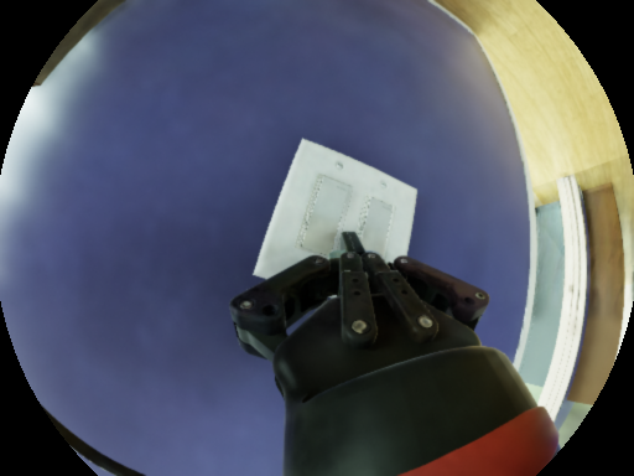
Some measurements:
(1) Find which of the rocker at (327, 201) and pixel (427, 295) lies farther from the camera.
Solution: rocker at (327, 201)
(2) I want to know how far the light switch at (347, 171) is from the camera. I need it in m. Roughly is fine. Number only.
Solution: 0.19
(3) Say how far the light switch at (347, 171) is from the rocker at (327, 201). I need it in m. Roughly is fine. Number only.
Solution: 0.04
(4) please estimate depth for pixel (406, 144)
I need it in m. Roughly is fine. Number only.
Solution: 0.23
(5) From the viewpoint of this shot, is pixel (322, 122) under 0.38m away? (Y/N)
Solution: Y.
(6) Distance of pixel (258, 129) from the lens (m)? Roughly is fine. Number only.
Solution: 0.18
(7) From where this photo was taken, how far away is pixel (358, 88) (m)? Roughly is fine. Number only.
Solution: 0.22
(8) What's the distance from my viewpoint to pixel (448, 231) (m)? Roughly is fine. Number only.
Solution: 0.23
